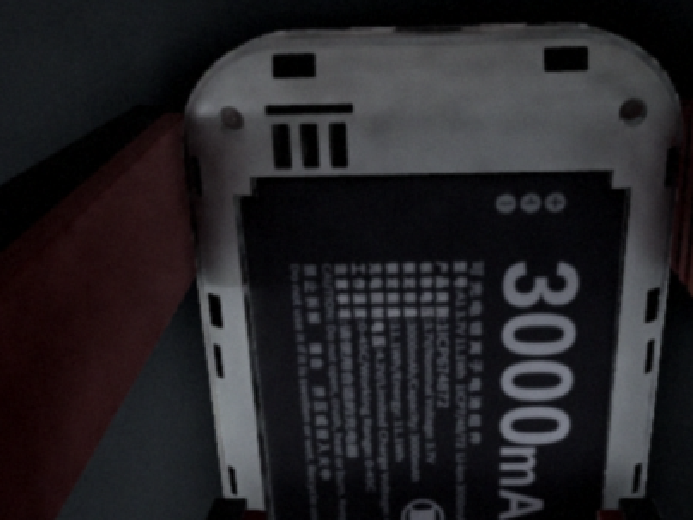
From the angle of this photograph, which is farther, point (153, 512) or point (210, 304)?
point (153, 512)

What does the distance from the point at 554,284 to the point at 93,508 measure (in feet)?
0.298

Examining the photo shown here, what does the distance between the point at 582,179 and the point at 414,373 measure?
35 mm

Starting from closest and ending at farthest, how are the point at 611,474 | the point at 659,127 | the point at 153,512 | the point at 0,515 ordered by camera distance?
the point at 0,515 < the point at 659,127 < the point at 611,474 < the point at 153,512

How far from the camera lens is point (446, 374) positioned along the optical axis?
0.401 feet

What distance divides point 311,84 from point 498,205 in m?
0.027

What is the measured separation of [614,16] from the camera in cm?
11.6

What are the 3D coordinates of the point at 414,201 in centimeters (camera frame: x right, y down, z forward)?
(0.8, -0.7, 11.2)

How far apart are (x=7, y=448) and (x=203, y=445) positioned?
0.086 meters

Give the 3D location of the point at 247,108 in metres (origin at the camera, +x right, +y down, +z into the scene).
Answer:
(-0.012, -0.018, 0.109)

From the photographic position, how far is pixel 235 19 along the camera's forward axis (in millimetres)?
120

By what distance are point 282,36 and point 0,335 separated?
0.187 ft

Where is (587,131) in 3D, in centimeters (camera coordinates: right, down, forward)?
(2.9, -1.5, 10.7)

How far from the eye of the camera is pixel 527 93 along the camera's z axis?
4.16 inches

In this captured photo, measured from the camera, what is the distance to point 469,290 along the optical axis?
11.7 cm

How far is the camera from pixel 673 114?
4.24 inches

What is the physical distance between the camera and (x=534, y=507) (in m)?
0.131

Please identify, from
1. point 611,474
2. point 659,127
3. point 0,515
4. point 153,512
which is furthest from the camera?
point 153,512

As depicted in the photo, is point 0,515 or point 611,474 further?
point 611,474

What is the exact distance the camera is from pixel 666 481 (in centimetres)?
14.6

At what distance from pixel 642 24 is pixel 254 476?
0.082 m

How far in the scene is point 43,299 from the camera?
7.2cm

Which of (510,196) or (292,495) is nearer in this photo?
(510,196)
